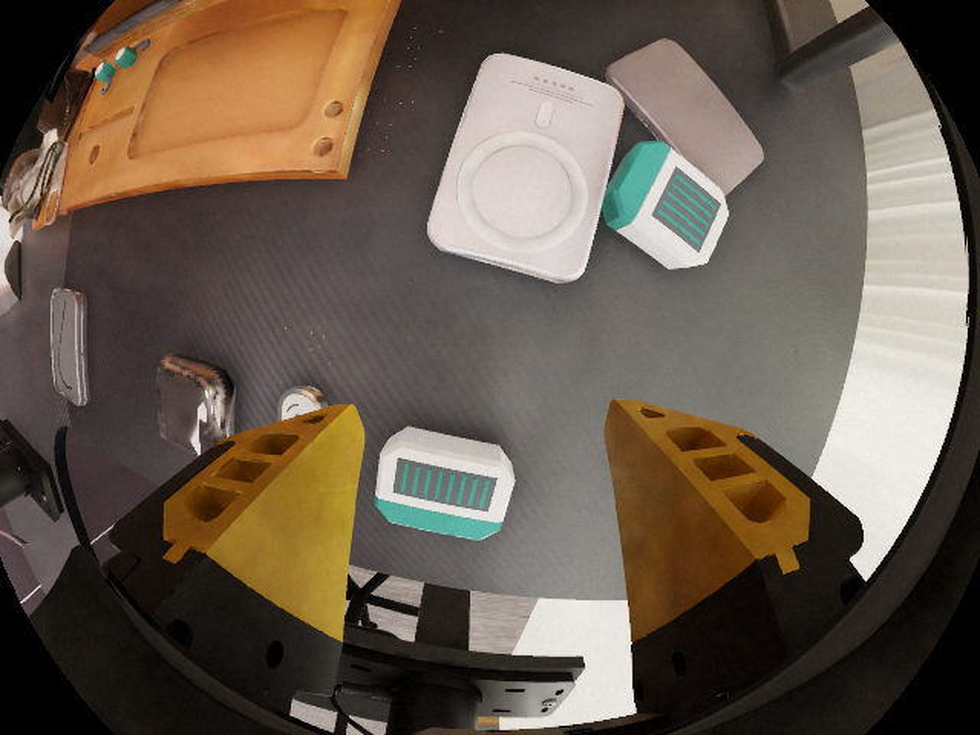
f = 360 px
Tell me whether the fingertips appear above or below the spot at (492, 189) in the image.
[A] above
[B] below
B
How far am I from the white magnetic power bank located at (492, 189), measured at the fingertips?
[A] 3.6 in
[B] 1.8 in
A
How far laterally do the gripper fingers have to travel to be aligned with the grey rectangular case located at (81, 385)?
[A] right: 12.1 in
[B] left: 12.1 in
B
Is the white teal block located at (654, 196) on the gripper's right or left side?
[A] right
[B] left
A
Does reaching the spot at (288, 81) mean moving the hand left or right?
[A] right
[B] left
B
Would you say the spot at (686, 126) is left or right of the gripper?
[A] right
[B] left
A
